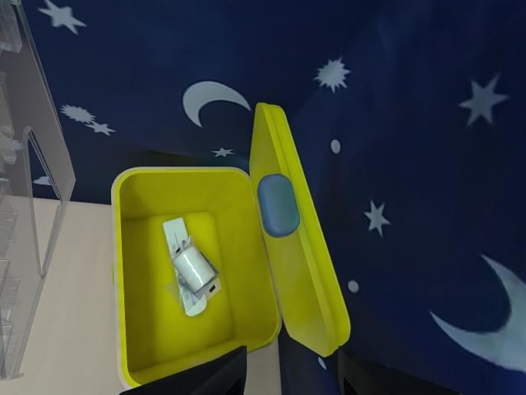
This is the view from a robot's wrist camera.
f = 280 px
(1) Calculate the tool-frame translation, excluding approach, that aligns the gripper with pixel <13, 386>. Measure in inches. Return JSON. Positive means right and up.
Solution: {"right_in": -11.4, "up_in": -4.8}
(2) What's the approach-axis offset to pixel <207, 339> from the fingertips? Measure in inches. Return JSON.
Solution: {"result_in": 9.9}
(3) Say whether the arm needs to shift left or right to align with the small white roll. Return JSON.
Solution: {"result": "left"}
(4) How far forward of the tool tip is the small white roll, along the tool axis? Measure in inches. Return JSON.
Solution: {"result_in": 9.1}
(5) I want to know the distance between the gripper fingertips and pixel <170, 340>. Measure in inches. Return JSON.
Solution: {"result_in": 12.0}
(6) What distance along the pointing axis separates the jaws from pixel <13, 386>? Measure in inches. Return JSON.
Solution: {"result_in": 6.1}
